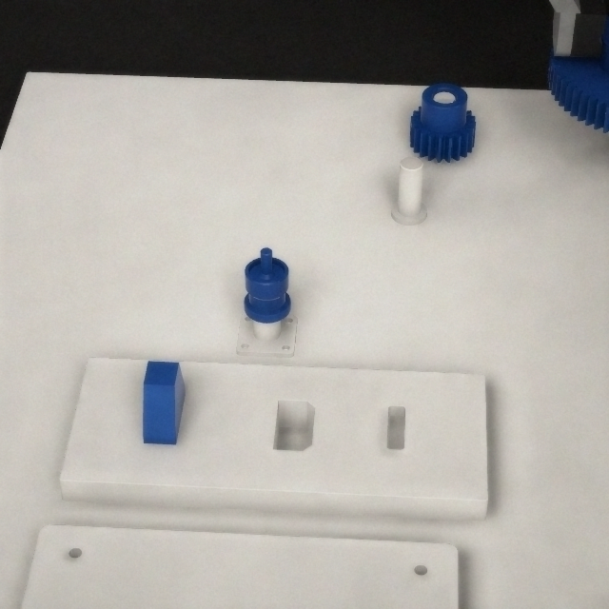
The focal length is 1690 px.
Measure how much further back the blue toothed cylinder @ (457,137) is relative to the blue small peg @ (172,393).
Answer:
Roughly 11.2 cm
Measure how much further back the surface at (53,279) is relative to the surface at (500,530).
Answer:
Roughly 8.0 cm
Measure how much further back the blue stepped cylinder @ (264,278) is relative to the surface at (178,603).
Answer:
Roughly 7.0 cm
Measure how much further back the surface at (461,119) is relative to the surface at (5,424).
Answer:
Roughly 8.8 cm
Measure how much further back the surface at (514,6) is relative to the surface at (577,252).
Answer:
Roughly 12.8 cm
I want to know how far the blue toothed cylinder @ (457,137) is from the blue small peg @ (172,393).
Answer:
Roughly 16.4 cm
